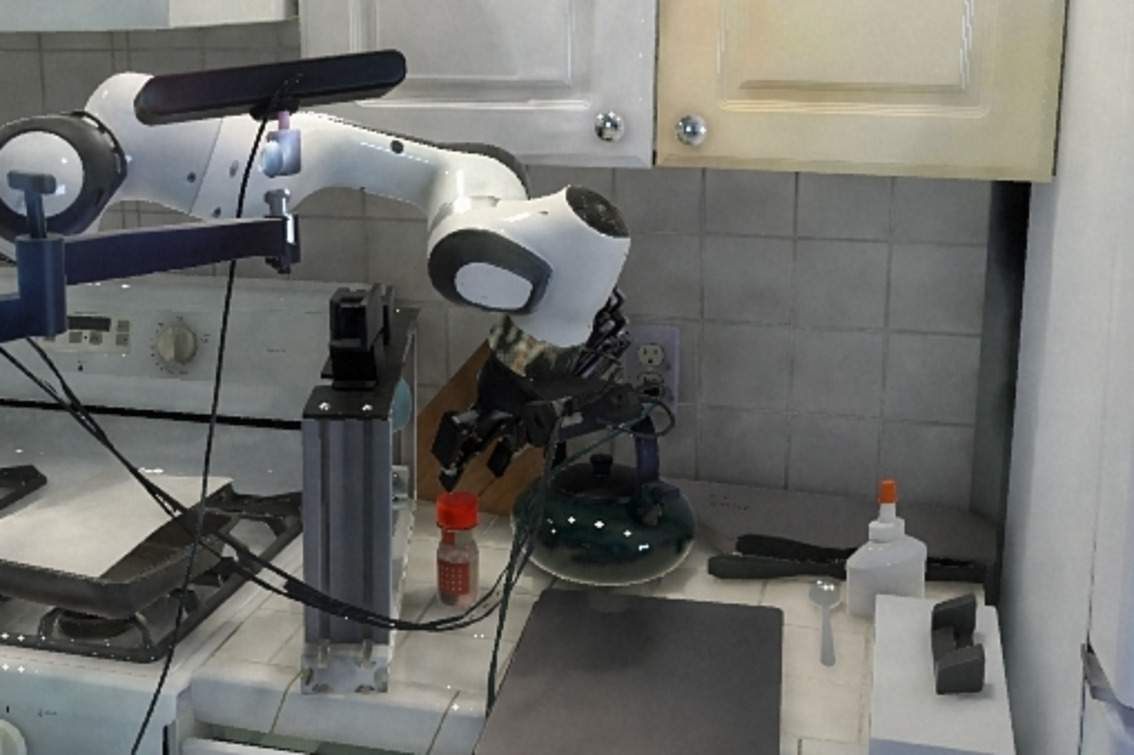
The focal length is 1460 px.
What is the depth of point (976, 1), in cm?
136.1
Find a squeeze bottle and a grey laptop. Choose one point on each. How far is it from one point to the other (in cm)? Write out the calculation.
Squeeze bottle: at (903, 571), depth ≈ 148.0 cm
Grey laptop: at (698, 667), depth ≈ 136.3 cm
Difference in the image plane ≈ 23.8 cm
Depth difference = 148.0 - 136.3 = 11.7 cm
Total distance = √(difference in the image plane² + depth difference²) = √(23.8² + 11.7²) = 26.5 cm
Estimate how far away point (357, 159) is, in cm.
136.0
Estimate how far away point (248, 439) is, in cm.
195.1
